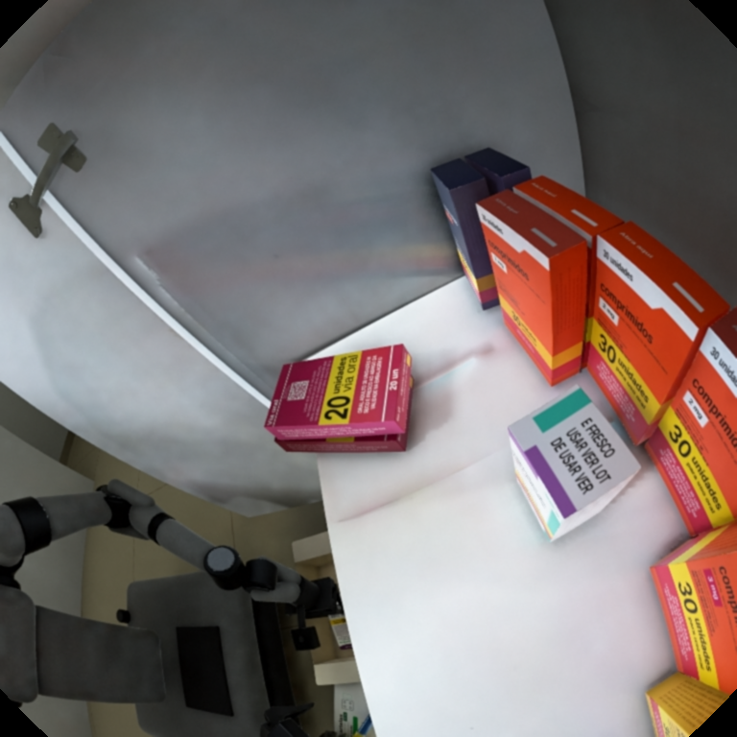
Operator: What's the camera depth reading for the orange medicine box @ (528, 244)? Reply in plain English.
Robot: Depth: 15 centimetres.
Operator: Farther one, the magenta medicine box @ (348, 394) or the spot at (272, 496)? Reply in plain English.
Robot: The spot at (272, 496), it's more distant.
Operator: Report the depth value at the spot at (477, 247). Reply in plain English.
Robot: The camera is 24 centimetres from the spot at (477, 247).
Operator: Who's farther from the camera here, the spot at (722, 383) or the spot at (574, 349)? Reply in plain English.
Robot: The farther one is the spot at (574, 349).
